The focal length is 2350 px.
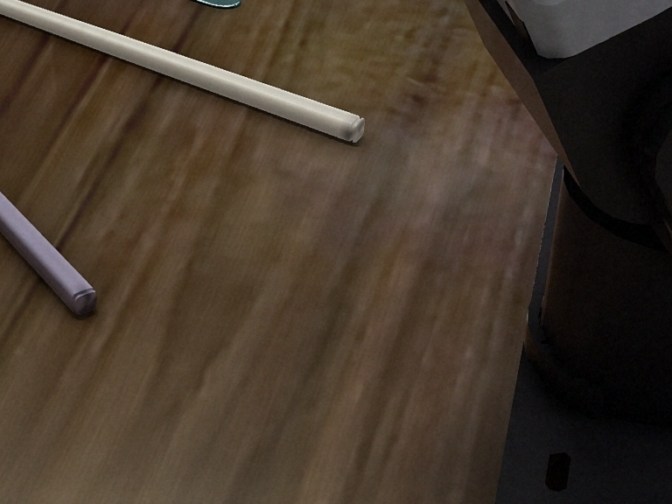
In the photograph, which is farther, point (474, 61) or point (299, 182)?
point (474, 61)

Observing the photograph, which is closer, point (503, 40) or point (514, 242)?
point (503, 40)

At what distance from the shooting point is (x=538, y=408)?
634 millimetres

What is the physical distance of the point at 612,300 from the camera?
612 mm

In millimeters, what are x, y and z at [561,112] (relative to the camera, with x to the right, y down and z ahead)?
(53, -33, 549)

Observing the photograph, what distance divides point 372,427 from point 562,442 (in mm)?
61

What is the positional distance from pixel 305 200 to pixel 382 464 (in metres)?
0.123

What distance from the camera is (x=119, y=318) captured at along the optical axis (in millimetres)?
690

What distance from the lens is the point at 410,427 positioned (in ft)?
2.166

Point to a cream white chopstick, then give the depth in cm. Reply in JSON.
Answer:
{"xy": [332, 122], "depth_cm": 76.8}

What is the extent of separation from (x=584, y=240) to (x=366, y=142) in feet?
0.565

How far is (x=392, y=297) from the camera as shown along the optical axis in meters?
0.706

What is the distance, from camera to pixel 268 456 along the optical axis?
2.122 ft

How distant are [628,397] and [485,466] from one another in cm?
4.7

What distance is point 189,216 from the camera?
73.2cm

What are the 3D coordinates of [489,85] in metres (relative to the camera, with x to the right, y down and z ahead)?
(0.052, -0.057, 0.803)

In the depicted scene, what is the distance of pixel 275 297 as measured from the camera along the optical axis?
0.703 meters

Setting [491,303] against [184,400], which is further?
[491,303]
